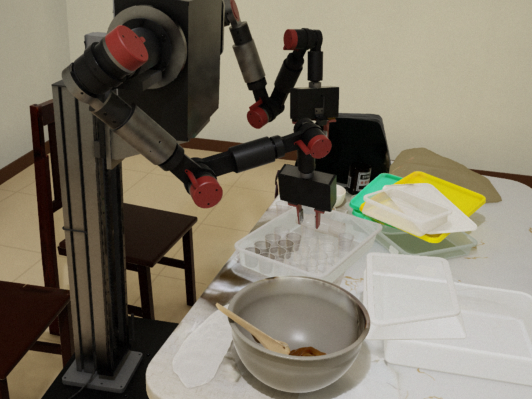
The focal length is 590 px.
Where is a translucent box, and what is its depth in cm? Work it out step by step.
Position in the image: (413, 209)
Edges: (365, 195), (441, 224)
Apparent span = √((441 − 365)² + (224 − 195)²) = 81 px
Physical span ≈ 20.5 cm
Distance = focal length × physical span ÷ apparent span = 590 × 20.5 ÷ 81 = 149.3 cm
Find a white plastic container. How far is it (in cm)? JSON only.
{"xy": [406, 284], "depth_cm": 131.1}
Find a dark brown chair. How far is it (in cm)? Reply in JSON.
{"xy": [152, 233], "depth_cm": 235.5}
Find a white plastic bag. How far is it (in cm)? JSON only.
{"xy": [210, 336], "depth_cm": 117.2}
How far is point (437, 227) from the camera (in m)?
1.525
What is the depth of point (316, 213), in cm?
152.4
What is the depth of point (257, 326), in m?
1.178
